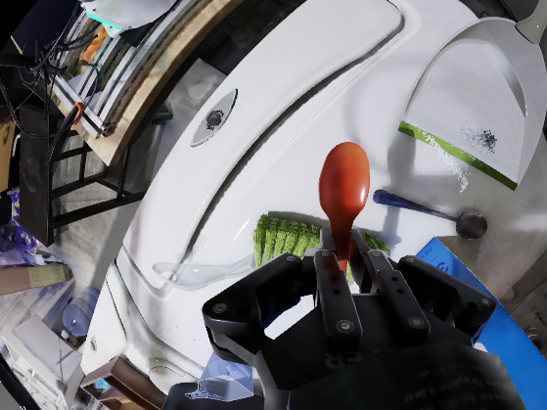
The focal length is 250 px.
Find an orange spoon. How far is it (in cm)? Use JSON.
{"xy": [336, 195], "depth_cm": 15.9}
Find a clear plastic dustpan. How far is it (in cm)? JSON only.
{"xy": [450, 94], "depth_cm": 20.7}
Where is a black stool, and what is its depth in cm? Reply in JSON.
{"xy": [34, 180], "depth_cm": 43.5}
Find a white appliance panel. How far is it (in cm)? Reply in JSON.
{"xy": [353, 30], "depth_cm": 20.3}
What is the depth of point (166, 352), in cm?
36.6
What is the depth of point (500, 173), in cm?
24.2
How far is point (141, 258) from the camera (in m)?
0.337
